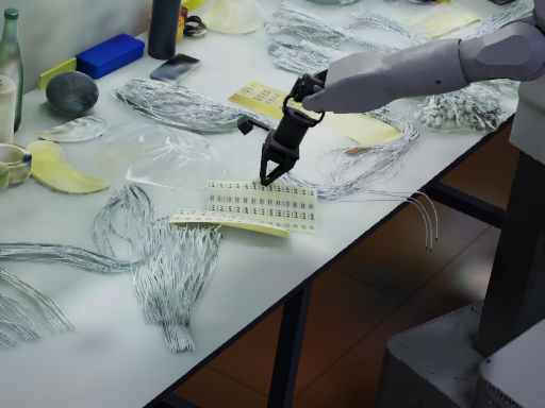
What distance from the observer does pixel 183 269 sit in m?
3.462

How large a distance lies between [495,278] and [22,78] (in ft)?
3.862

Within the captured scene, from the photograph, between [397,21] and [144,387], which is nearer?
[144,387]

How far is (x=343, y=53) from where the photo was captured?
434.5cm

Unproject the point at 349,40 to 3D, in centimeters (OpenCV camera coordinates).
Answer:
(18.8, -39.9, 443.7)

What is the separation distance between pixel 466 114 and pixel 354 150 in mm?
313

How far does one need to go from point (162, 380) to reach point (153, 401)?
0.049m

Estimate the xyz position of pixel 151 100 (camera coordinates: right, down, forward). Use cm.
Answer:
(-26.4, -22.7, 397.4)

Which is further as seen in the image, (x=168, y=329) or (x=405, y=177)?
(x=405, y=177)

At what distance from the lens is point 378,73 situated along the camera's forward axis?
354.8 centimetres

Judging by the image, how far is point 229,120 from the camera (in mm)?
3959

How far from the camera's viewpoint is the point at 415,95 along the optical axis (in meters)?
3.559

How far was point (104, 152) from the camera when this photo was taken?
3.811 m

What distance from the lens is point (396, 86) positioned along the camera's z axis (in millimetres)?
3550

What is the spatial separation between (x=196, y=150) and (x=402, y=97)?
0.492m

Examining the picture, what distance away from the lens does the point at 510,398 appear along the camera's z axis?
12.980 ft

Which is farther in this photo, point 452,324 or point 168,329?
point 452,324
